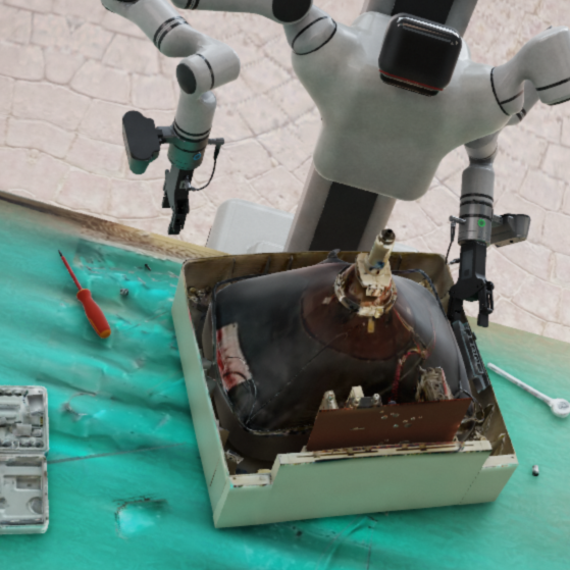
Along the viewing direction, how far away is the white wrench at (x=565, y=409)? Tell me briefly.
Answer:
Depth: 8.1 ft.
Any idea how far the red screwdriver at (x=90, y=312) is from the dark bracket at (x=474, y=361)? Tell me briefly.
Answer:
Roughly 2.1 ft in a straight line.
At what distance from the camera does the red screwdriver at (x=90, y=312) appear? Tell me briefly.
Answer:
About 7.8 ft.
Guess how far the dark bracket at (x=474, y=361) is from the lens. Tell me briefly.
Answer:
7.7 ft.
Tell me the distance from the camera to the spot at (x=185, y=196). Tell me briefly.
Answer:
Somewhere near 7.4 ft.
